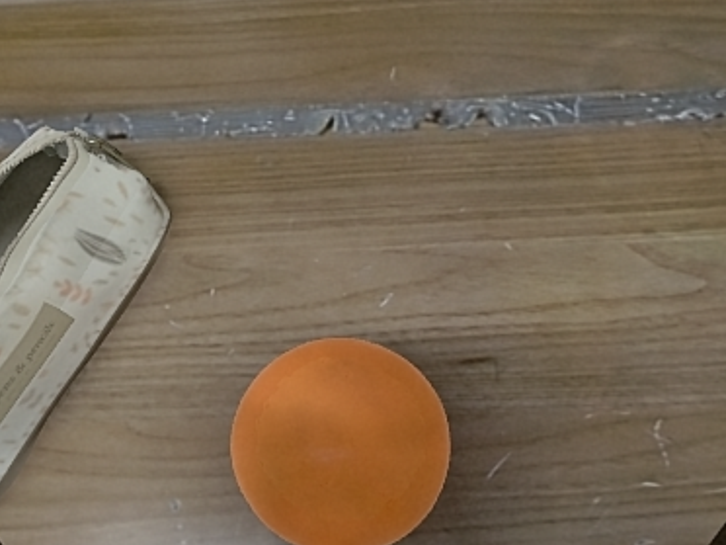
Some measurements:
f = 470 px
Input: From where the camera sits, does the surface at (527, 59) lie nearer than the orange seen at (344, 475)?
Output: no
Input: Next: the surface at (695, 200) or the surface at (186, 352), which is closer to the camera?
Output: surface at (186, 352)
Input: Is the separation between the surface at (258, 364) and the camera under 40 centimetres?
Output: yes
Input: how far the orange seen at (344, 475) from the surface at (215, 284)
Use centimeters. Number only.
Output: 12.9
